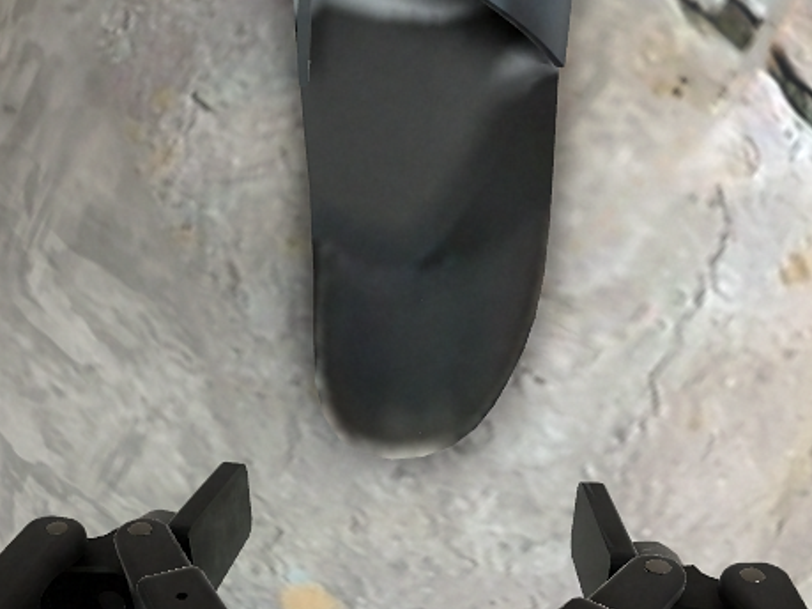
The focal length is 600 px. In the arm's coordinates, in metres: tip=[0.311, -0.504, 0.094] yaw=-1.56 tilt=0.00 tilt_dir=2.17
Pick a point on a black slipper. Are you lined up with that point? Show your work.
Black slipper: pixel (450, 130)
Where the gripper would land: (427, 412)
Offset right in the image ≈ 0.003 m
Offset up in the image ≈ 0.104 m
Image right, in the arm's axes = (cos(yaw), sin(yaw)) = (cos(-1.56), sin(-1.56)) = (0.011, -1.000)
Image up, in the arm's axes = (-sin(yaw), cos(yaw)) = (1.000, 0.011)
Move = offset right · image right + offset up · image up = 0.003 · (0.011, -1.000) + 0.104 · (1.000, 0.011) = (0.104, -0.002) m
Target = tip + move = (0.311, -0.504) + (0.104, -0.002) = (0.415, -0.506) m
Distance to move = √(0.104² + (-0.002)²) = 0.104 m
Lined up (within 0.02 m)? 0.104 ≥ 0.02, so no
